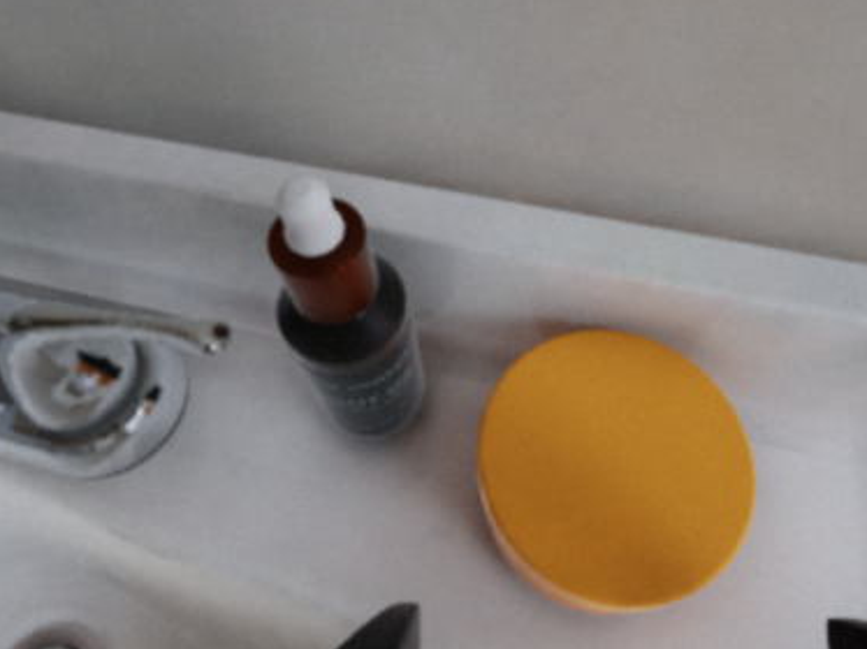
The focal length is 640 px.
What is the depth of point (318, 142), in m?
0.21
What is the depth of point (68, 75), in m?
0.21
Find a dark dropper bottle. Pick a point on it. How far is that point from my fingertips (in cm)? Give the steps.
Where the fingertips would meet: pixel (623, 639), depth: about 13.1 cm
Dark dropper bottle: pixel (383, 385), depth: about 18.3 cm
Forward = object depth - fingertip depth = 18.3 - 13.1 = 5.2 cm
Right of the fingertips: about -5.5 cm
Down from the fingertips: about -4.1 cm
Straight-line distance = sqrt(forward^2 + right^2 + down^2) = sqrt(5.2^2 + (-5.5)^2 + (-4.1)^2) = 8.6 cm
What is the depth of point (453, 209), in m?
0.19
